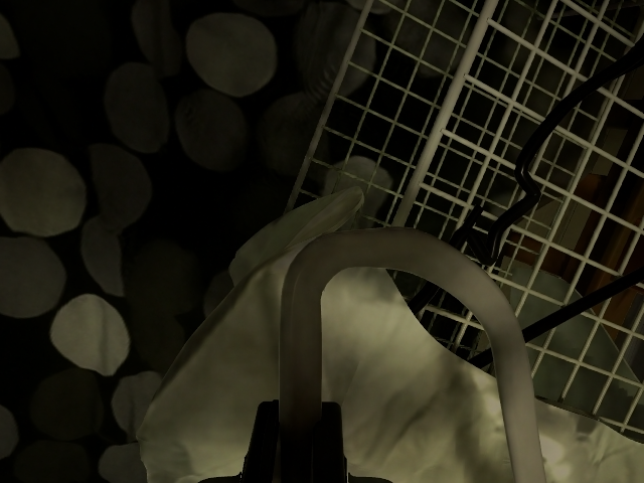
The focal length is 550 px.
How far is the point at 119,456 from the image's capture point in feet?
1.96

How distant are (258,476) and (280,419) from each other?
19 millimetres

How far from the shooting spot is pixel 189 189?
560 millimetres

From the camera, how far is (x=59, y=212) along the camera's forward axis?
519mm

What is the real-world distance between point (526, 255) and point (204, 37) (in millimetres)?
496

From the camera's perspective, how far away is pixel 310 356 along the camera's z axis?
0.13 m

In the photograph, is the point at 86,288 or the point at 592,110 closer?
the point at 86,288

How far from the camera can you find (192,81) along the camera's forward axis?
1.753 feet

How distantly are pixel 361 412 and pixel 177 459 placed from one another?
0.10 meters

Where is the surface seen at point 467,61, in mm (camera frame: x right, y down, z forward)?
(67, -83, 253)

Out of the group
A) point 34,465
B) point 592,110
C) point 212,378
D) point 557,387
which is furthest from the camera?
point 592,110

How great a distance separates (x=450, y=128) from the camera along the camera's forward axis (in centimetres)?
61.9

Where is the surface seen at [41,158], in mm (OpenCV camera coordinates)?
(-258, -77, 506)

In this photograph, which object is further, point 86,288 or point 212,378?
point 86,288

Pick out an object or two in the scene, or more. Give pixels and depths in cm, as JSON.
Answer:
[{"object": "white wire rack", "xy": [360, 20], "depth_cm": 42.9}, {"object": "black clothes hanger", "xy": [525, 179], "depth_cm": 27.0}]

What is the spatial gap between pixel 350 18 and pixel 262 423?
0.51 meters

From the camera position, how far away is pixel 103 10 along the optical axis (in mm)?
494

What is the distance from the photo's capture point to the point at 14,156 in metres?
0.49
